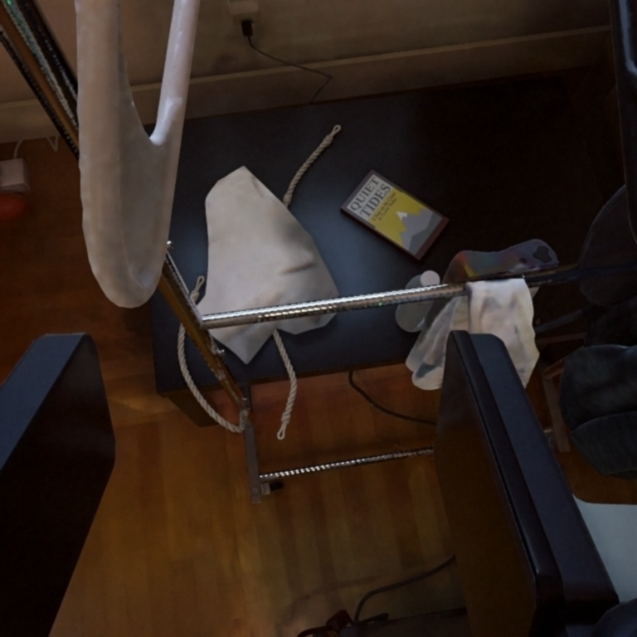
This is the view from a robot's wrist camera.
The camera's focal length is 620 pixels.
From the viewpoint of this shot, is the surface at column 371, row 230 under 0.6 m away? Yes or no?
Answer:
no
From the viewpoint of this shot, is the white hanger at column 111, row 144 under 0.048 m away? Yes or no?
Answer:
no
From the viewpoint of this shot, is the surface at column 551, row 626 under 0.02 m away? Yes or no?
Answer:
no
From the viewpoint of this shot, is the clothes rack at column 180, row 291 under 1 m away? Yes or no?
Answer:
yes
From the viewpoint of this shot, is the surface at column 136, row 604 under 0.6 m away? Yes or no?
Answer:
no
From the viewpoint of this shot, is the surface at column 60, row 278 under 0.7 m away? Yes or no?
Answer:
no
